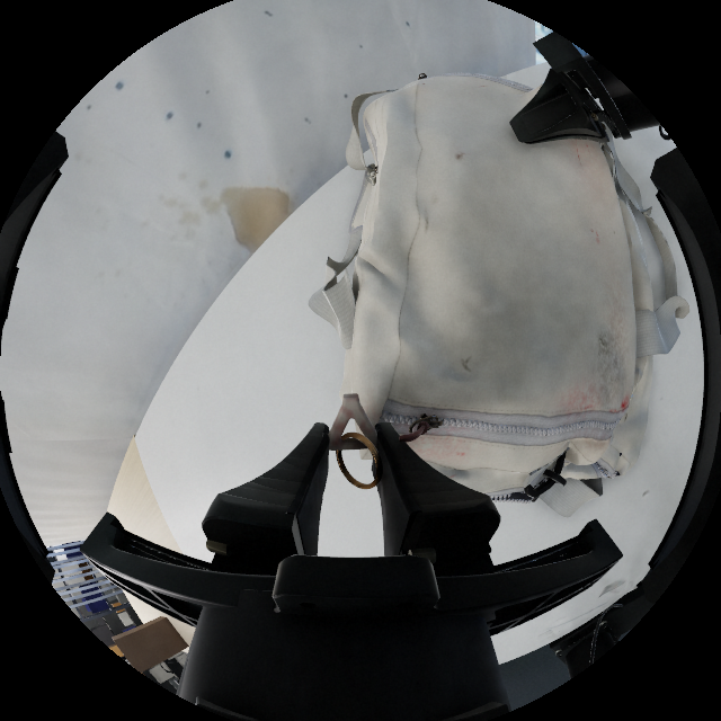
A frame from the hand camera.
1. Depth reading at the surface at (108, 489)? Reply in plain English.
Depth: 62.7 cm.
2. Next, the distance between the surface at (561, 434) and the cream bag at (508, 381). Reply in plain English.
About 5.6 cm, straight-line.
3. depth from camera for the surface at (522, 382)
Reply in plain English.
Around 12.2 cm.
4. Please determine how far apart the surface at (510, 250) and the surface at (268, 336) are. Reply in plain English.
Just about 29.6 cm.
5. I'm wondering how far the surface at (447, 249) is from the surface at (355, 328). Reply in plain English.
Close to 6.7 cm.
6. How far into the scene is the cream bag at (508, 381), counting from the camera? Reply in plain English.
12.3 cm from the camera.
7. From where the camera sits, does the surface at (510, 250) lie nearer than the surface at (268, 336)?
Yes.
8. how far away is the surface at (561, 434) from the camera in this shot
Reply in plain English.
Approximately 12.3 cm.
